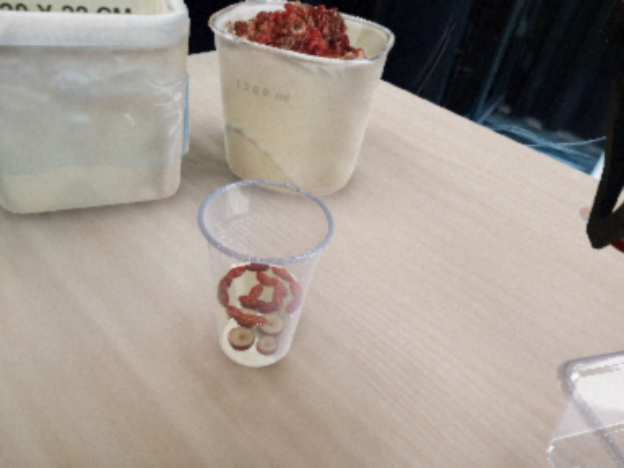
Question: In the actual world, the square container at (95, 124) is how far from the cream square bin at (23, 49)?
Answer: 2.4 inches

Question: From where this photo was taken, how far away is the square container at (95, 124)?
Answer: 12.9 inches

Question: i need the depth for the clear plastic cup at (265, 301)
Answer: 9.4 inches

